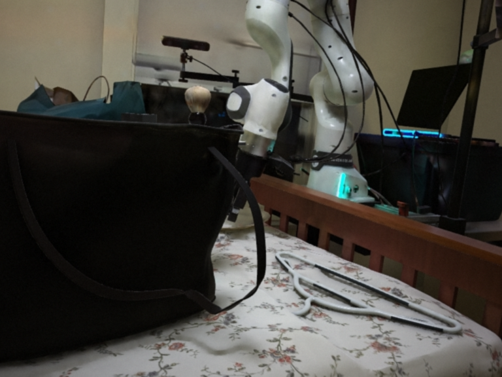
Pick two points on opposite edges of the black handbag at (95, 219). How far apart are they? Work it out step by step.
Actual size ≈ 29.6 cm
Opposite edges: (95, 119), (95, 343)
Apparent size = 343 − 119 = 224 px
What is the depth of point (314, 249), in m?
1.173
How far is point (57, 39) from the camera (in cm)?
180.9
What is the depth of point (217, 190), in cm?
68.2
